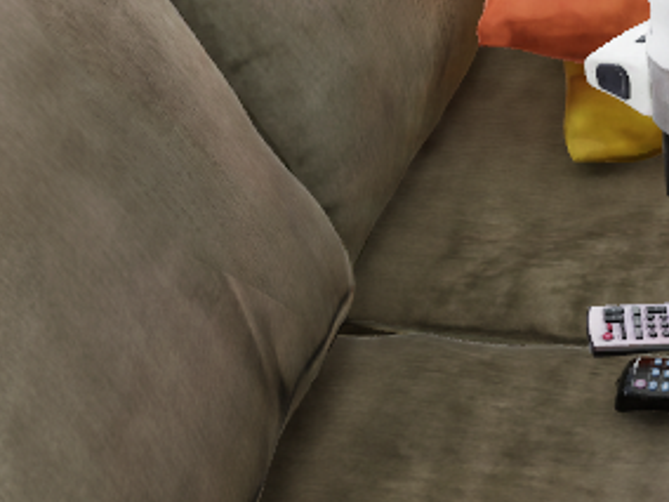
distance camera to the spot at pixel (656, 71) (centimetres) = 101
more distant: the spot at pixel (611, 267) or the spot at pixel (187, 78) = spot at pixel (611, 267)
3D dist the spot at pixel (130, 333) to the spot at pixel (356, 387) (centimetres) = 33
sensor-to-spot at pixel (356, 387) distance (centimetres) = 133
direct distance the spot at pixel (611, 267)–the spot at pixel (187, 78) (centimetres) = 41
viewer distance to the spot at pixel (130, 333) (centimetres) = 104
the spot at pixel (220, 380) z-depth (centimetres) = 112
